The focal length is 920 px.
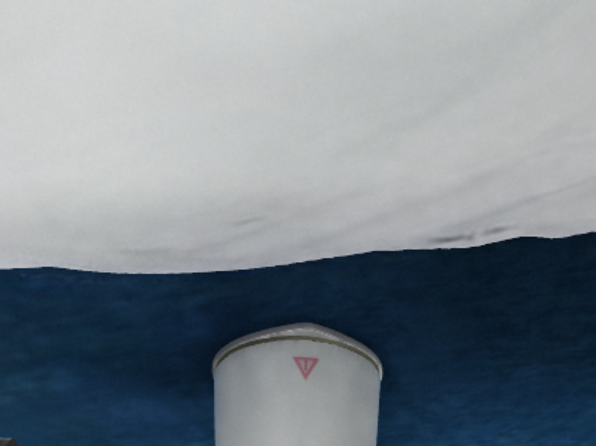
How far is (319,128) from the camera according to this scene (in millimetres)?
269

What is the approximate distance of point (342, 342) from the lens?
37.1 centimetres

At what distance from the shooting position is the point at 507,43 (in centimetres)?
24.1

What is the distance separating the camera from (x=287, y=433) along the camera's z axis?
345 millimetres

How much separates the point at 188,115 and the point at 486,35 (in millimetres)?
85

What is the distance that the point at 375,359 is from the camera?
38.4cm

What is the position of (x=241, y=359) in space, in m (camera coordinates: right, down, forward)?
(-0.023, 0.056, 0.370)

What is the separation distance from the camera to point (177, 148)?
0.276 metres

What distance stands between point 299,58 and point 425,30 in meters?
0.034

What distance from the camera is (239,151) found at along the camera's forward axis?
0.277 meters

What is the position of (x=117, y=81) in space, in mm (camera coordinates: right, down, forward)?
(-50, -38, 253)

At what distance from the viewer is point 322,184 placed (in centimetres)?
29.0

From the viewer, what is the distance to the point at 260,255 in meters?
0.322

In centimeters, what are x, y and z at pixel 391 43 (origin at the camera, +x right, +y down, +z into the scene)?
(2.4, -4.6, 24.2)
